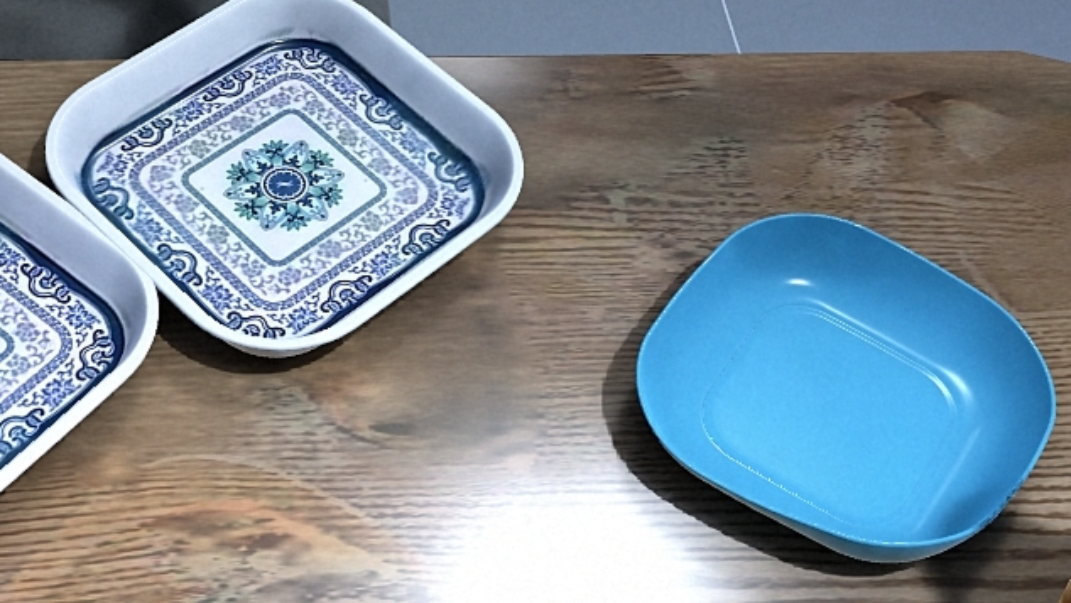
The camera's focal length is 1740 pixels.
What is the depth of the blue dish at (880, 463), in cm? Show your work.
Actual size ≈ 13.3 cm
Opposite edges: (677, 291), (1020, 487)
Size in pixels = sqrt((1020 - 677)^2 + (487 - 291)^2) = 395 px
Depth = focal length * actual size / size in pixels = 1740 * 13.3 / 395 = 58.6 cm
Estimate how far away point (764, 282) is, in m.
0.653
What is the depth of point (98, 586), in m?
0.557
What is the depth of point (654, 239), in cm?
67.2
